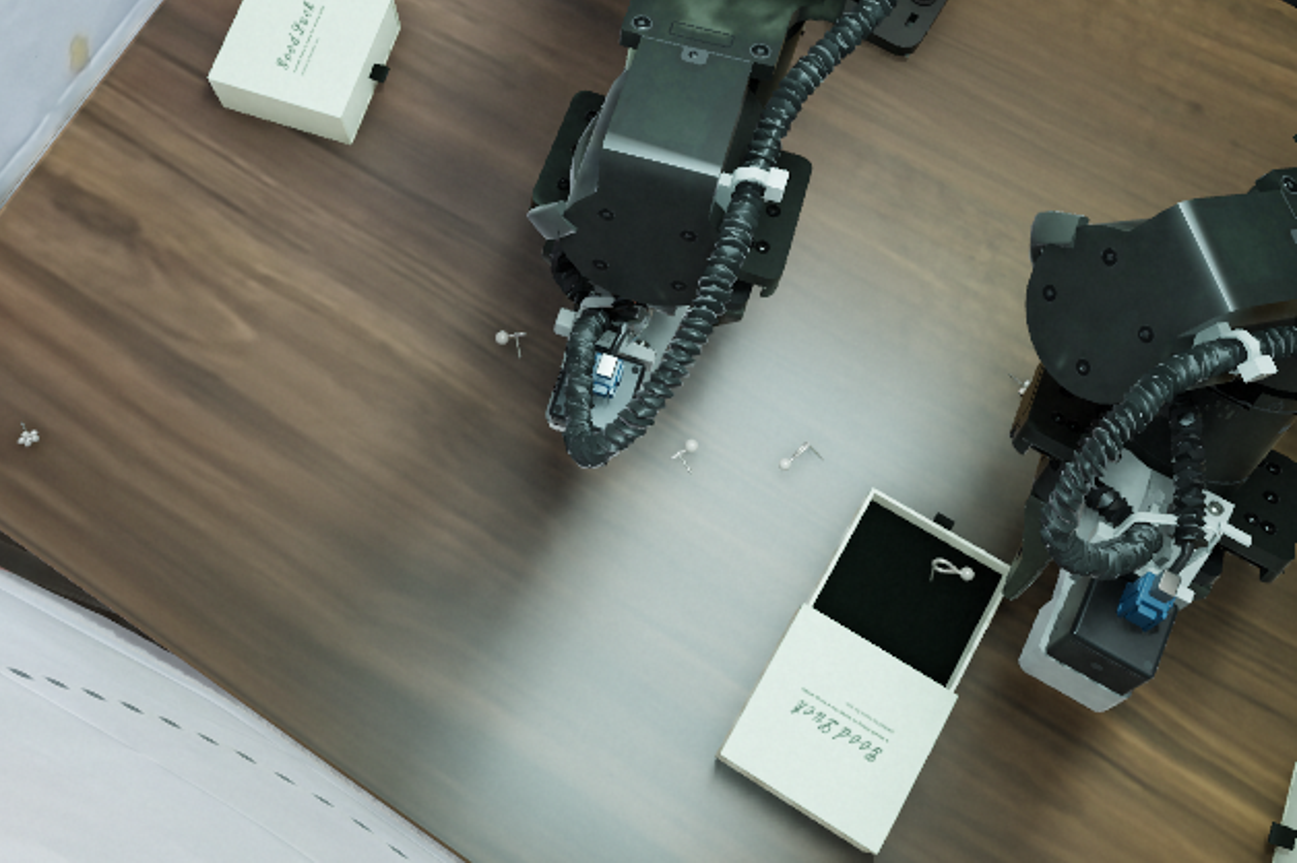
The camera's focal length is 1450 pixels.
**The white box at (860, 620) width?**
approximately 8.0 cm

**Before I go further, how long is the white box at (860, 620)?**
approximately 15.3 cm

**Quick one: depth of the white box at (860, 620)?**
approximately 67.5 cm

